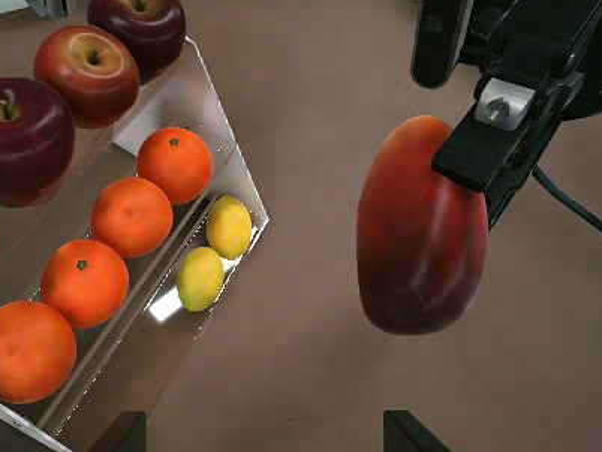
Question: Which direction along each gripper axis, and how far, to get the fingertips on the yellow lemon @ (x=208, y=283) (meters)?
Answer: Left: 0.051 m, up: 0.025 m, forward: 0.385 m.

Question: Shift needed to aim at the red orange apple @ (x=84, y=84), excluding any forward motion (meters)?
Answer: Left: 0.126 m, up: 0.181 m.

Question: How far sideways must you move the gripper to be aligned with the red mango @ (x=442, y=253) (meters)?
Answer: Right: 0.063 m.

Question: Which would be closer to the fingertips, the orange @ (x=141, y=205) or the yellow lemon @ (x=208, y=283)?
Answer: The orange.

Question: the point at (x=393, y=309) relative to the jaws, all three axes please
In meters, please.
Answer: Right: 0.047 m, up: 0.036 m, forward: 0.024 m.

